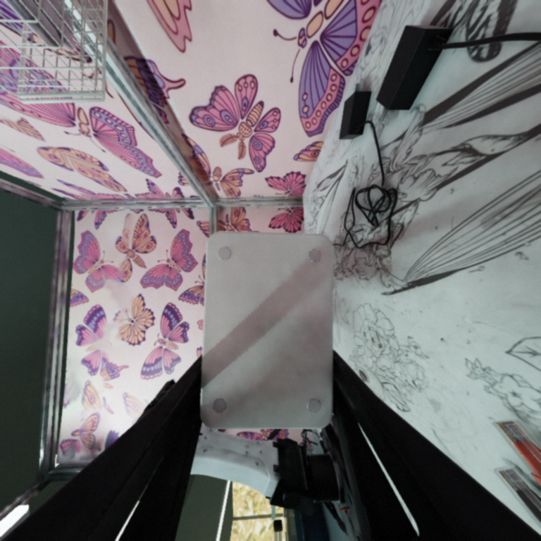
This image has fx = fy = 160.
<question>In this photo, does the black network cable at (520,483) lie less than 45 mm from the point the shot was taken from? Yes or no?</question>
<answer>No.</answer>
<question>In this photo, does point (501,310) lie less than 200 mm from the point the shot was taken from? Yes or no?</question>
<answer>Yes.</answer>
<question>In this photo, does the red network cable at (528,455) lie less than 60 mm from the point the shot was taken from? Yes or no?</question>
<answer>No.</answer>
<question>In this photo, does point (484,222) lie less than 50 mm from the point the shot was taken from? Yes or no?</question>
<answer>No.</answer>
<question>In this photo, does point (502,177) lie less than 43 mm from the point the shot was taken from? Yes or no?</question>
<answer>No.</answer>
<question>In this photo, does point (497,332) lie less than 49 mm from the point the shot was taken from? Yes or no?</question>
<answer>No.</answer>
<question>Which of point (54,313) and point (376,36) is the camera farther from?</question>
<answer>Point (54,313).</answer>
